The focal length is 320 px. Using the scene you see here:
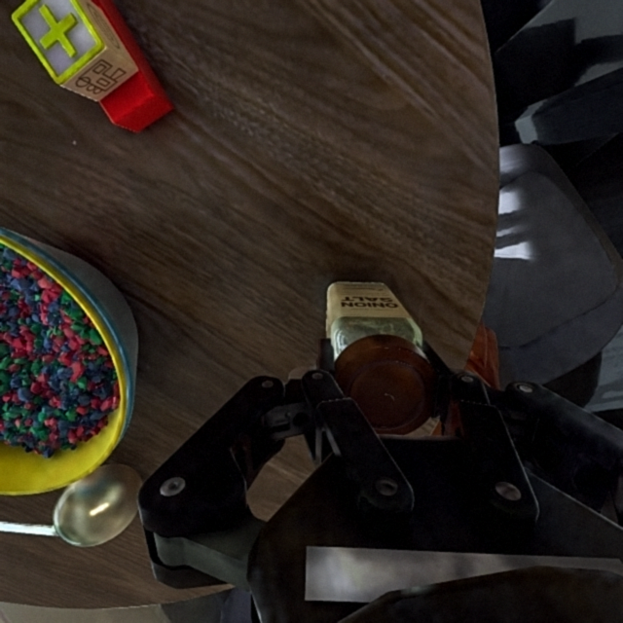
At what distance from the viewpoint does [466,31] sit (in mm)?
187

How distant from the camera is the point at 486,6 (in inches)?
38.98

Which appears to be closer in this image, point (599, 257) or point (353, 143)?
point (353, 143)

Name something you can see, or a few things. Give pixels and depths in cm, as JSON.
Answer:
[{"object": "wooden cube block", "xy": [91, 48], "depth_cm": 14.3}, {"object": "yellow bowl", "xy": [73, 467], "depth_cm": 21.1}, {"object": "silver utensil", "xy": [92, 516], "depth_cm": 25.4}, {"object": "blue bowl", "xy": [105, 292], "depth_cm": 19.7}, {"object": "red block", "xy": [130, 97], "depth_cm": 17.4}]

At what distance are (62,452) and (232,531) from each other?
0.22 m

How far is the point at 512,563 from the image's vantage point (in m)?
0.06

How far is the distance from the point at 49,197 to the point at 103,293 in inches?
3.52

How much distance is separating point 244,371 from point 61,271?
0.14 meters

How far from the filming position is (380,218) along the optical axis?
222 millimetres

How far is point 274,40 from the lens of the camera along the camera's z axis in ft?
0.62

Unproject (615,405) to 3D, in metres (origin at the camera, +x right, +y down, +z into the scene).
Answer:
(1.400, 0.432, 1.494)

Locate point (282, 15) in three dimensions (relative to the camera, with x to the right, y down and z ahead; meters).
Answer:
(-0.016, -0.168, 0.184)

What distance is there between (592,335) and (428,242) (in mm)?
1034

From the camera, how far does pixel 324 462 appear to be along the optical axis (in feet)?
0.28

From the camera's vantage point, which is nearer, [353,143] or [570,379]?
[353,143]

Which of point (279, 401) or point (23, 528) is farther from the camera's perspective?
point (23, 528)

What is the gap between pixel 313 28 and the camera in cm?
18.7

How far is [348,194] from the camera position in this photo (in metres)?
0.22
